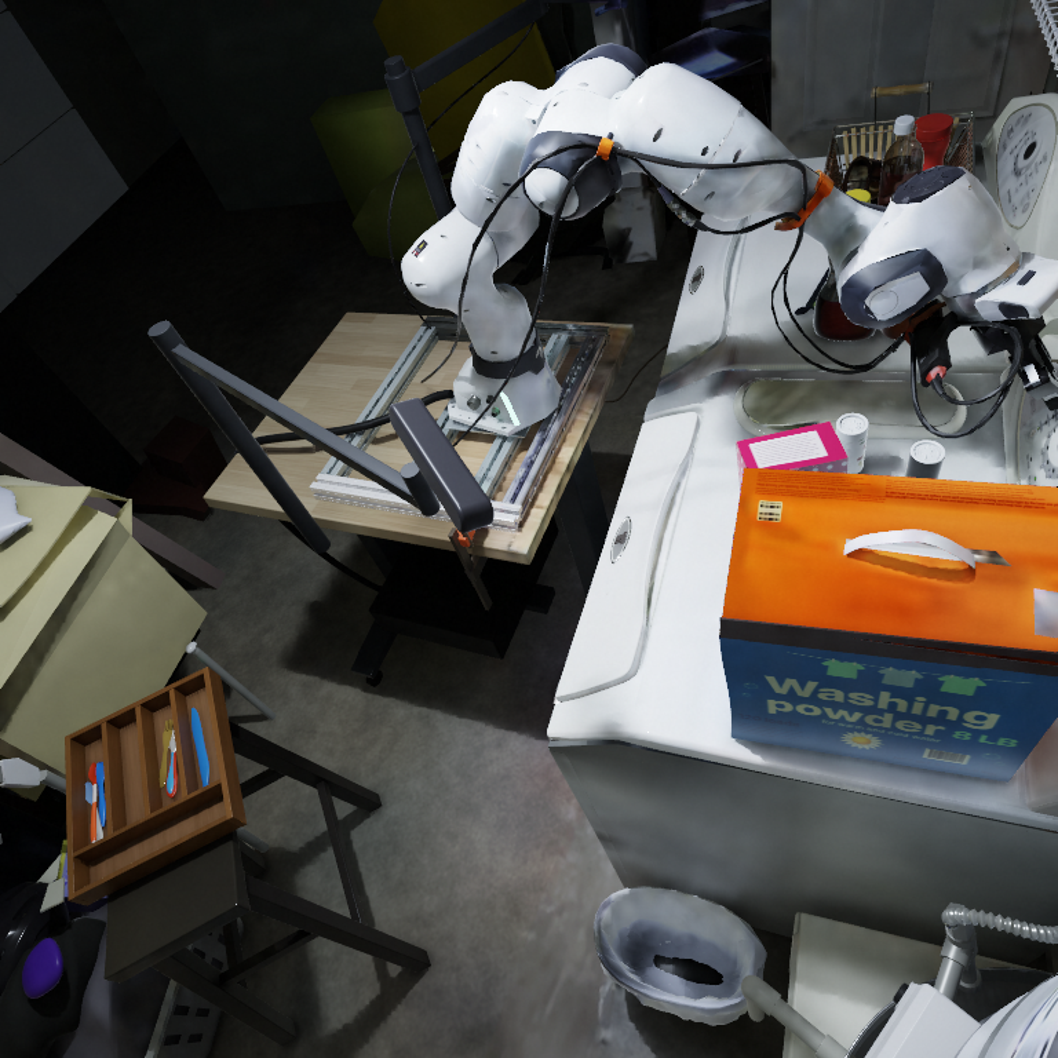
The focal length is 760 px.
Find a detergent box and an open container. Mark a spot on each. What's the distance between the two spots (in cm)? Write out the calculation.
Detergent box: pixel (970, 597), depth: about 65.3 cm
Open container: pixel (655, 936), depth: about 157.6 cm
Gap across the image: about 79.4 cm
Depth gap = 157.6 - 65.3 = 92.3 cm
Distance = sqrt(gap across the image^2 + depth gap^2) = sqrt(79.4^2 + 92.3^2) = 121.8 cm
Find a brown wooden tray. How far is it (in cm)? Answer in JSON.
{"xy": [121, 739], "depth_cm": 141.3}
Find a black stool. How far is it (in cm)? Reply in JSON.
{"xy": [166, 925], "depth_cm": 118.1}
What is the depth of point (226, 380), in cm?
101.2
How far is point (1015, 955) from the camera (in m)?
1.174
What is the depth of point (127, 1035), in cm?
149.4
